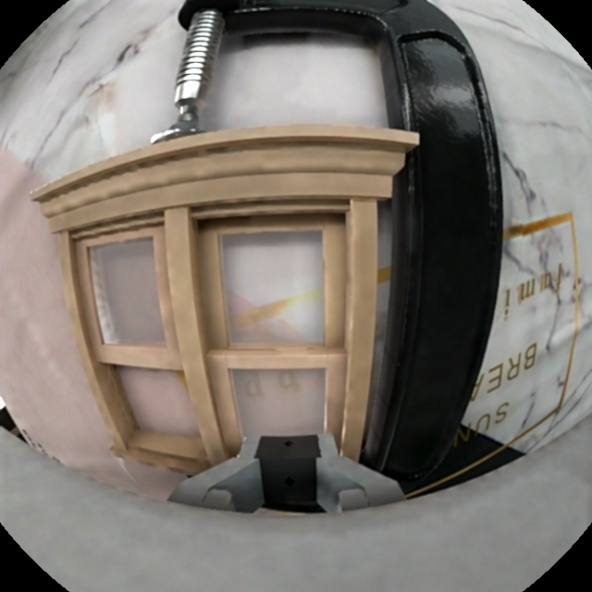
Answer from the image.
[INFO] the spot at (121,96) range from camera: 7.9 centimetres
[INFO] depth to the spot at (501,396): 11.9 centimetres
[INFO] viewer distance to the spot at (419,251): 7.9 centimetres
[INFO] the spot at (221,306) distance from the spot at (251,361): 2.4 centimetres
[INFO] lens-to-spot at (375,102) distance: 8.4 centimetres
